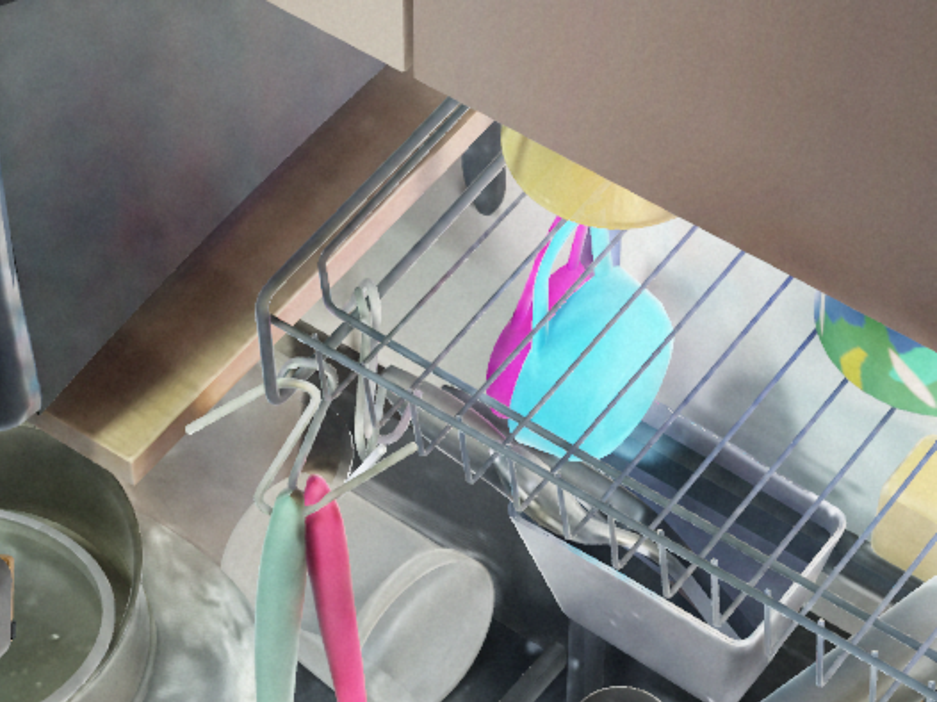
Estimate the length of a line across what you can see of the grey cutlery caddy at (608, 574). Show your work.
Real size ≈ 12.2 cm
Endpoints: (507, 512), (762, 670)
Size in the image = √((762 - 507)² + (670 - 512)²) = 300 px
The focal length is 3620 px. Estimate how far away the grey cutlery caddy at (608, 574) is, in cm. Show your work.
Distance from the camera = focal length × real size / size in the image = 3620 × 12.2 / 300 = 147.2 cm
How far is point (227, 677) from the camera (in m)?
1.658
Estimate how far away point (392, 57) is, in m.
1.013
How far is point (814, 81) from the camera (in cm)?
90.6
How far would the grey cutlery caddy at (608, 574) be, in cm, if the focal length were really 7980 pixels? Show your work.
Distance from the camera = focal length × real size / size in the image = 7980 × 12.2 / 300 = 324.5 cm
